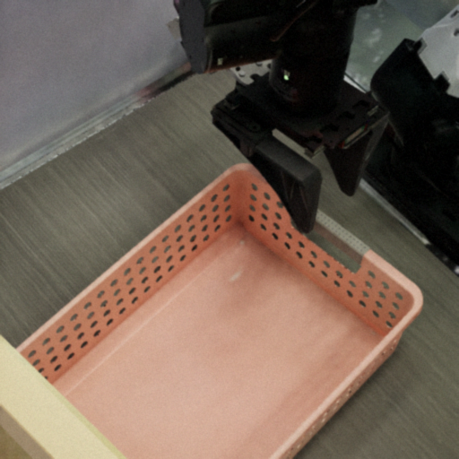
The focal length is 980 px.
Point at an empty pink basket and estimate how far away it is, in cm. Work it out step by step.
Location: (220, 372)
Opposite edges: (139, 243), (324, 423)
Size in the image = √((324 - 139)² + (423 - 243)²) = 258 px
Actual size ≈ 21.9 cm
Distance = focal length × actual size / size in the image = 980 × 21.9 / 258 = 83.2 cm
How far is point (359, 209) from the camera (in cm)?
94.8
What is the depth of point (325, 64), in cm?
71.3
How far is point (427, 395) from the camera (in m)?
0.840
